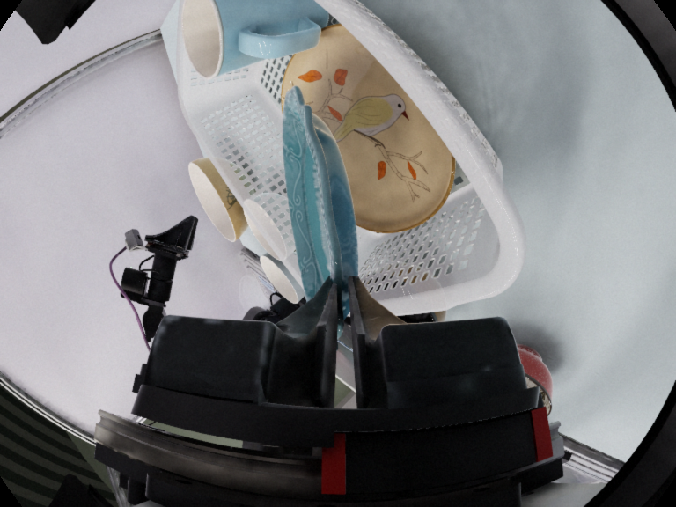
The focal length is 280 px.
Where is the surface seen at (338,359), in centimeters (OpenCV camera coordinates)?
(0.1, 34.3, 85.8)

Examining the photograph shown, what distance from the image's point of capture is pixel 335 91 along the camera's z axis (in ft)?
0.777

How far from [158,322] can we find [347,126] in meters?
0.559

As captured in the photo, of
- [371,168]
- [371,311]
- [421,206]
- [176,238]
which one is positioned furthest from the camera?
[176,238]

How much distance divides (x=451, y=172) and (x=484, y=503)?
0.650 feet

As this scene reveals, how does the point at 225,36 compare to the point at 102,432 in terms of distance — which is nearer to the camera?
the point at 102,432

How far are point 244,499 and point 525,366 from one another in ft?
0.923

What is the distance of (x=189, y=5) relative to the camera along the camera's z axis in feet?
0.470

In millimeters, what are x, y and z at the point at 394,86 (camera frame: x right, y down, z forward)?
(45, -133, 192)

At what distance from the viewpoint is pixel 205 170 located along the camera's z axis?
0.438 meters

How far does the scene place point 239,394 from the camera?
0.031 meters

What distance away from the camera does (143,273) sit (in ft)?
1.730

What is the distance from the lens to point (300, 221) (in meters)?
0.298

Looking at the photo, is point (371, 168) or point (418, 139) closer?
point (418, 139)

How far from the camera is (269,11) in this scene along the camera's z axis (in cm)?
15.0

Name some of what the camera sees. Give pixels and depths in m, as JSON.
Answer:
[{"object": "white plastic basket", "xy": [504, 227], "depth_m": 0.105}, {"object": "teal plate", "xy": [329, 233], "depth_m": 0.124}]

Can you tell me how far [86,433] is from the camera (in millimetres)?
590

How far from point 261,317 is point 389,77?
599mm
